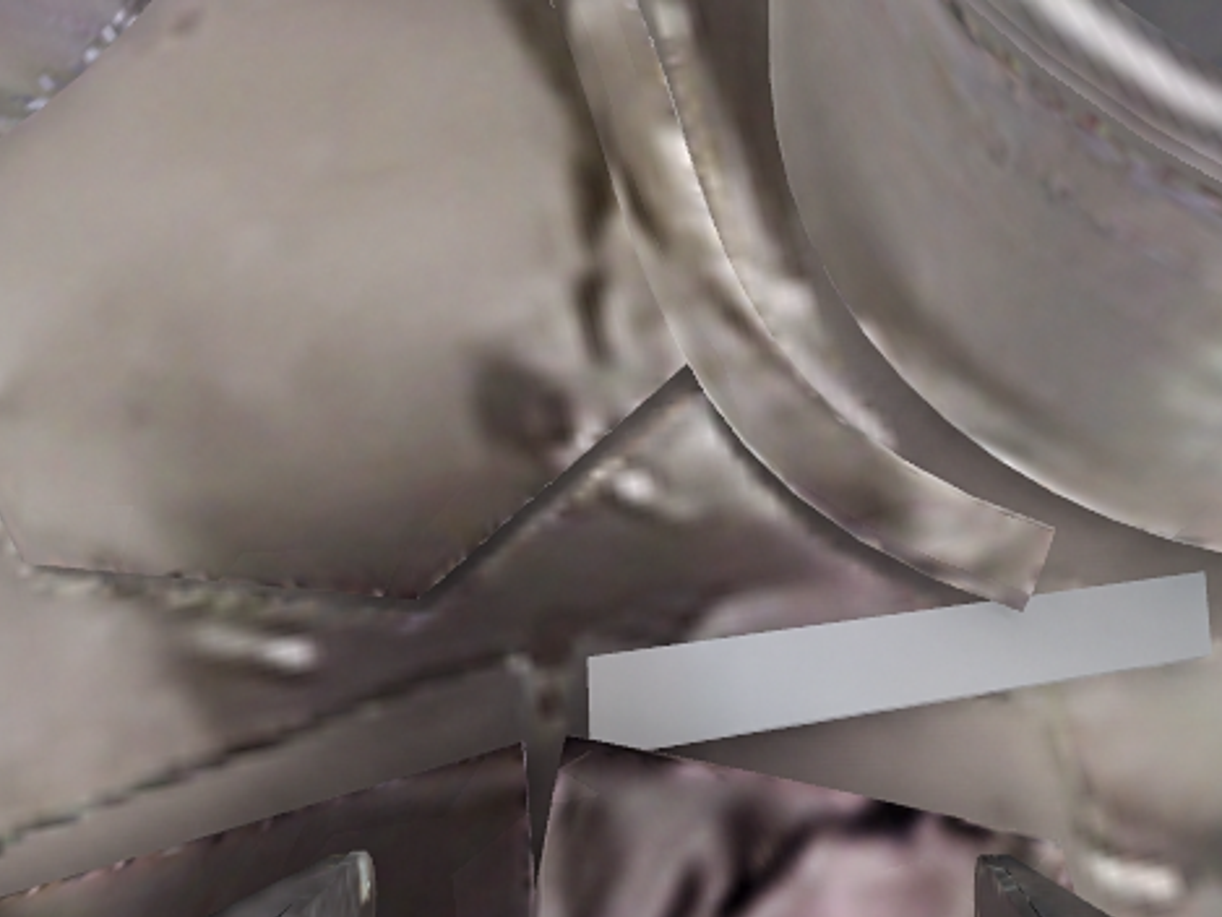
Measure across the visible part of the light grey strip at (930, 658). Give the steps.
Physical span ≈ 8.0 cm
Opposite edges: (589, 707), (1208, 619)
Span in the image = √((1208 − 589)² + (707 − 619)²) = 625 px
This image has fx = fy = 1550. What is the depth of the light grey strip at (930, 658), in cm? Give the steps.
Depth = focal length × physical span / span in the image = 1550 × 8.0 / 625 = 19.8 cm
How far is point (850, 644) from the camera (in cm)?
19.8
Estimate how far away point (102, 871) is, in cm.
18.7
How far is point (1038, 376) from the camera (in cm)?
17.1
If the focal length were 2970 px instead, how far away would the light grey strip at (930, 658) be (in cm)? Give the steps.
Depth = focal length × physical span / span in the image = 2970 × 8.0 / 625 = 38.0 cm
